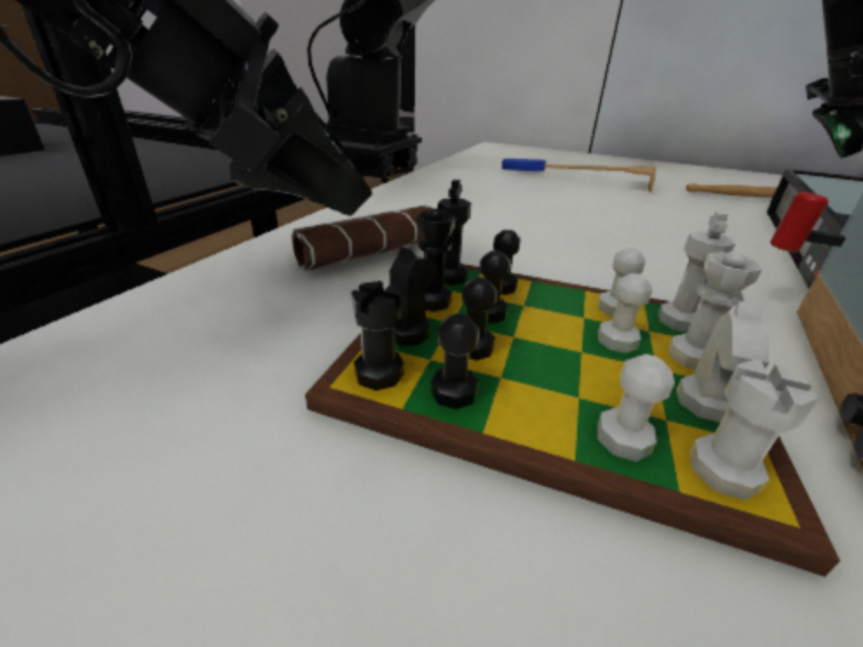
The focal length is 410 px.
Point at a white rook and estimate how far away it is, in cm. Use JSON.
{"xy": [741, 429], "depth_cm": 13.8}
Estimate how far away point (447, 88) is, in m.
0.844
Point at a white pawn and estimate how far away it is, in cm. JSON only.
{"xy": [618, 335], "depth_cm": 21.4}
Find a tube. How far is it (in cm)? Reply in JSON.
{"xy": [401, 229], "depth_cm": 33.3}
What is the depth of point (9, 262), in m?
0.305
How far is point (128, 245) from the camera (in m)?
0.365
